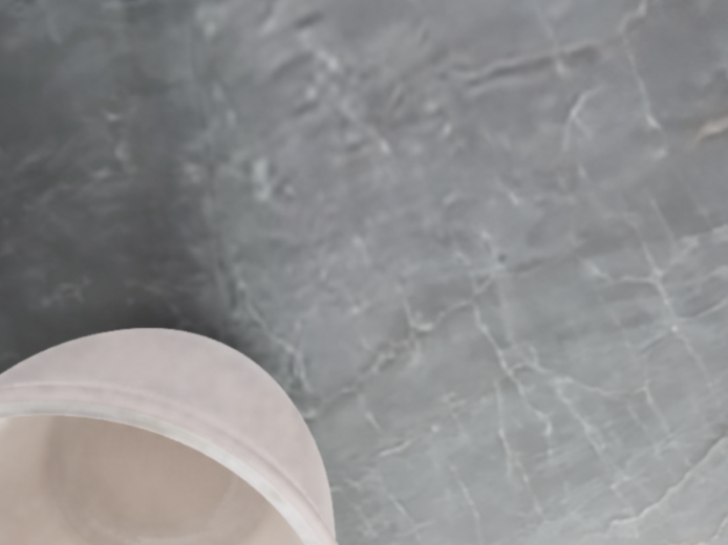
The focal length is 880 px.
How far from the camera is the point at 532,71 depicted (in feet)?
0.710

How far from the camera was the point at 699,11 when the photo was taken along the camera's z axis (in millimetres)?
216

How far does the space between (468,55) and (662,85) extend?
0.165ft

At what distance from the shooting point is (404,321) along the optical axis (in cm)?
22.4

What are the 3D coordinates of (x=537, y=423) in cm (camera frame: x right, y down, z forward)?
(4.6, 4.0, 23.0)

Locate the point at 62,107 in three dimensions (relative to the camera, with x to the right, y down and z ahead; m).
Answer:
(-0.070, -0.038, 0.211)

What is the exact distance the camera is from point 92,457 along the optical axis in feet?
0.705

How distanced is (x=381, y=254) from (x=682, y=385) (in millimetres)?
89

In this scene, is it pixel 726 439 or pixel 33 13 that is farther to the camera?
pixel 726 439

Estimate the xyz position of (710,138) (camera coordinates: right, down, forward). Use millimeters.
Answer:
(89, -34, 221)

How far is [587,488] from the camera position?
0.234m

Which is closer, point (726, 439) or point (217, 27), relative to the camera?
point (217, 27)

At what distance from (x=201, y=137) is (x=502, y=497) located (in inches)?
4.76

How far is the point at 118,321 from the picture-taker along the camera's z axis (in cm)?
22.0

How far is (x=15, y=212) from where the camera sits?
0.214 m

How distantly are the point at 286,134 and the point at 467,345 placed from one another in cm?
7.0

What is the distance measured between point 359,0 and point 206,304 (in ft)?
0.270

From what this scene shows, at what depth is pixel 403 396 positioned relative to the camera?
227 mm

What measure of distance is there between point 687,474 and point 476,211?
94 millimetres

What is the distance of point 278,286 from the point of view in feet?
0.725
